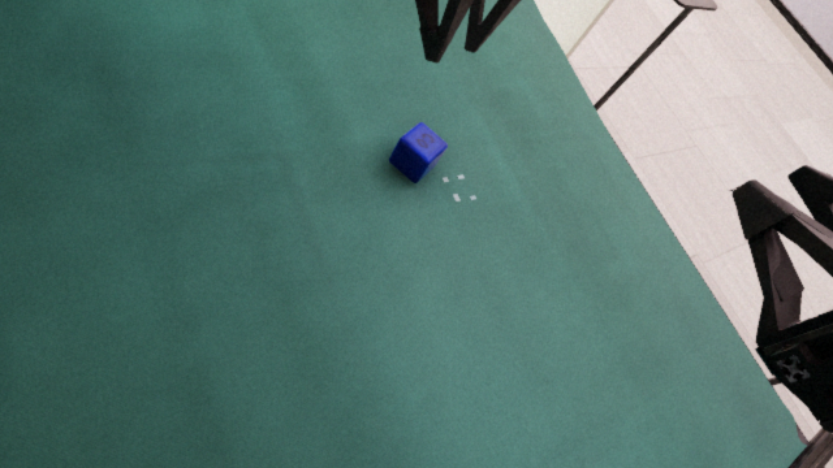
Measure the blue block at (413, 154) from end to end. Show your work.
Actual size: about 5.3 cm
Opposite edges: (400, 171), (434, 132)
Size in pixels = sqrt((434 - 400)^2 + (171 - 132)^2) = 52 px
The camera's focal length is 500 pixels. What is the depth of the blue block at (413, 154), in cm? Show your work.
Depth = focal length * actual size / size in pixels = 500 * 5.3 / 52 = 51.0 cm
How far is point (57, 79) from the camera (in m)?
0.408
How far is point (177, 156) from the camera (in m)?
0.421
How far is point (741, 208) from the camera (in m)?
0.258
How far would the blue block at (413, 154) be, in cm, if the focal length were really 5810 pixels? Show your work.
Depth = focal length * actual size / size in pixels = 5810 * 5.3 / 52 = 592.2 cm
